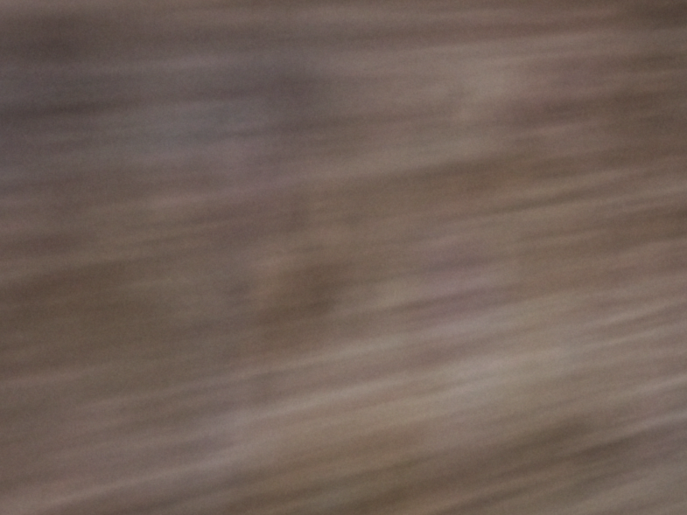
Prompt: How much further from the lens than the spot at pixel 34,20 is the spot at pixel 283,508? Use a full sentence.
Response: The range offset of the spot at pixel 283,508 beyond the spot at pixel 34,20 is 95 mm.

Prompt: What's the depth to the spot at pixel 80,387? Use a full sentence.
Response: Along the camera's viewing axis, the spot at pixel 80,387 is 329 mm out.

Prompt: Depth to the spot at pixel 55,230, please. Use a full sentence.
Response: The estimated depth of the spot at pixel 55,230 from the camera is 309 mm.

